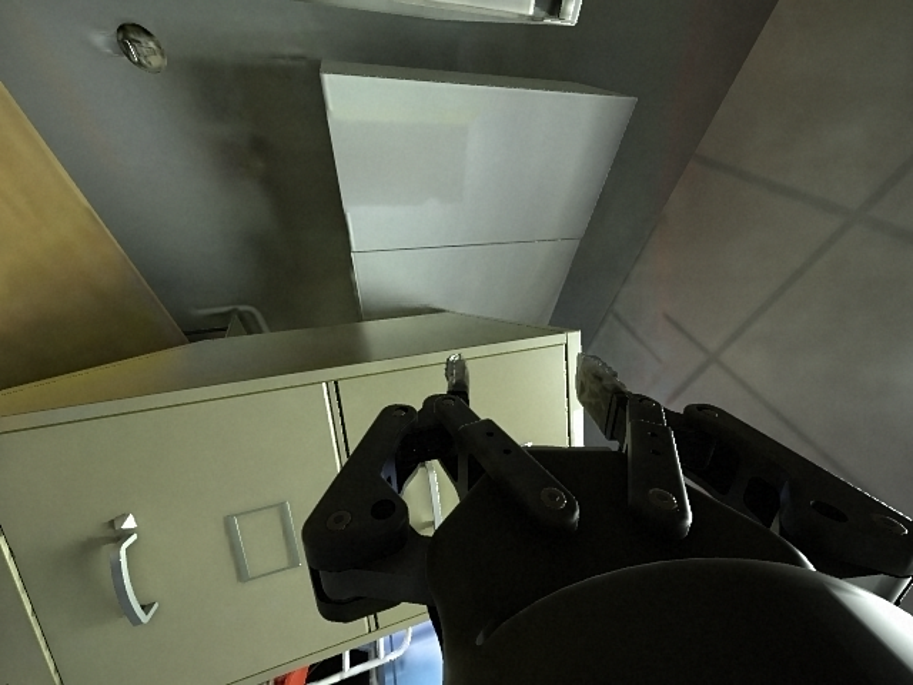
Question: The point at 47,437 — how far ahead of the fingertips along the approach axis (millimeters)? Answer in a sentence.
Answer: Measured along the approach axis, the fingertips are short of the point at 47,437 by 72 mm.

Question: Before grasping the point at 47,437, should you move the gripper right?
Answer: no

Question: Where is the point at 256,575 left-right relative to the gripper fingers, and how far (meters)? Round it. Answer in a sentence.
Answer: Relative to the jaws, the side-to-side position of the point at 256,575 is 0.27 m left.

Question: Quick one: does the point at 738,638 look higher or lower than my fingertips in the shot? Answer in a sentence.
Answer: The point at 738,638 is lower in the shot.

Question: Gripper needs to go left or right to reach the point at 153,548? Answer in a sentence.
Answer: To grasp the point at 153,548, the jaws have to slide left.

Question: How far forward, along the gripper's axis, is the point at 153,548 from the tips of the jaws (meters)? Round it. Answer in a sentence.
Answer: The approach-axis offset between the TCP and the point at 153,548 is 0.06 m.

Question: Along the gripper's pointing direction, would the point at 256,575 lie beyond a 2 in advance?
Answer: yes

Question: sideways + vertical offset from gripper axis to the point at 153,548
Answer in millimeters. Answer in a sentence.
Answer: To line the gripper up with the point at 153,548 in its own frame, it should move 361 mm left and 240 mm down.

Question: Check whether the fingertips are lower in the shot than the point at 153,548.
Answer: No.

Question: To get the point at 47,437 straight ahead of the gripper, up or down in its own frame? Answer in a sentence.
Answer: In gripper coordinates, pointing straight at the point at 47,437 requires the gripper to move down.

